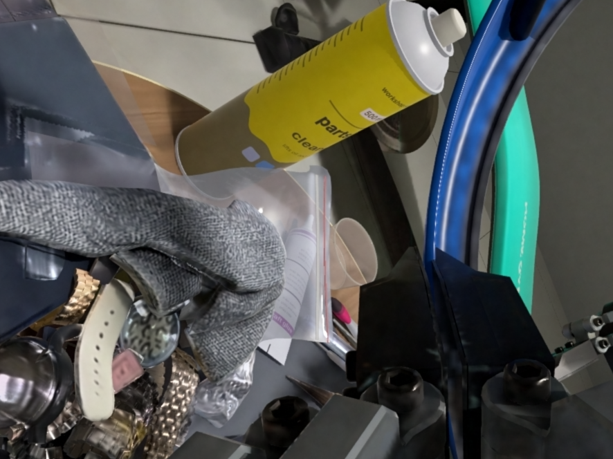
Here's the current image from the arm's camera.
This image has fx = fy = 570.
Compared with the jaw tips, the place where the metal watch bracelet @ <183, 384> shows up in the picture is lower.
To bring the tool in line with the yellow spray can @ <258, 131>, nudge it left.
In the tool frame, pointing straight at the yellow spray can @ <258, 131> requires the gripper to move down.
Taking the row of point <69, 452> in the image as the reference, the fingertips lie above it.
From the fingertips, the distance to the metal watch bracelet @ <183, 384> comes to 10.1in.
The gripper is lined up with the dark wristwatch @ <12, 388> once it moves 7.0in to the left and 4.2in down.
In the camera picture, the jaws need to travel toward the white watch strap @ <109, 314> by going down.
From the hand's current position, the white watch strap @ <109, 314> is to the left.
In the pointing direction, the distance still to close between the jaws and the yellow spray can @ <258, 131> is 10.7in.
